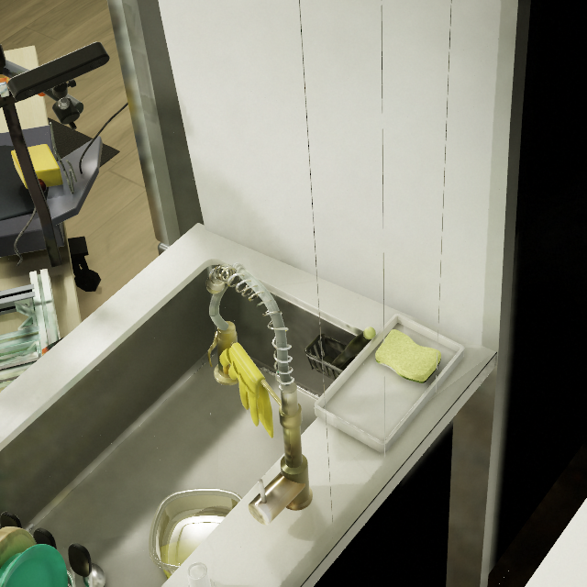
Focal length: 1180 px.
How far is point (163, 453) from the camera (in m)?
2.231
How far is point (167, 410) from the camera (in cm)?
230.2
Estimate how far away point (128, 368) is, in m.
2.192
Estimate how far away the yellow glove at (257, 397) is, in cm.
188.0
